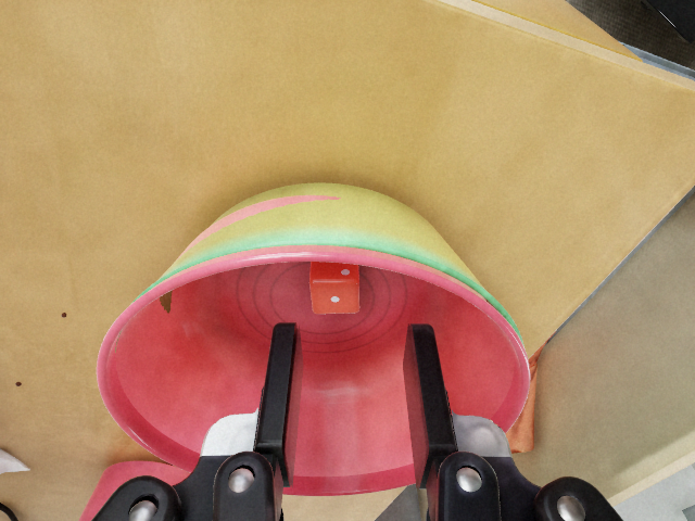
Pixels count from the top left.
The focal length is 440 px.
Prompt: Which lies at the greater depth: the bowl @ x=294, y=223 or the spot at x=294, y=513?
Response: the spot at x=294, y=513

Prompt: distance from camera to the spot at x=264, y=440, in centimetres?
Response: 9.7 centimetres

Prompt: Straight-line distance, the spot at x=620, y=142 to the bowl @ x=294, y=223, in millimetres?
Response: 97 millimetres

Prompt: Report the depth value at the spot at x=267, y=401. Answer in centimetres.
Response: 10.5 centimetres

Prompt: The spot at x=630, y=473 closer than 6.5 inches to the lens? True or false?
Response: false

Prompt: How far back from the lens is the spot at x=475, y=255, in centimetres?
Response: 15.5 centimetres

